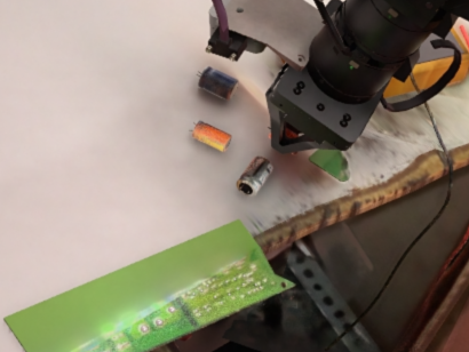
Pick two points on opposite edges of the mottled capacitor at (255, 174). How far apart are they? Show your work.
Real size ≈ 3.1 cm
Endpoints: (242, 193), (266, 159)
Apparent size = sqrt((266 - 242)^2 + (193 - 159)^2) = 42 px
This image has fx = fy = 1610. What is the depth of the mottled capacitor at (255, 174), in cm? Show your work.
Depth = focal length * real size / apparent size = 1610 * 3.1 / 42 = 118.8 cm
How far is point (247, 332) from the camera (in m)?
1.725
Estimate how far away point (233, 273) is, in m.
1.102
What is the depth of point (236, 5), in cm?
109.9
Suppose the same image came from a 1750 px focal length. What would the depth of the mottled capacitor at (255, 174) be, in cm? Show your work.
Depth = focal length * real size / apparent size = 1750 * 3.1 / 42 = 129.2 cm
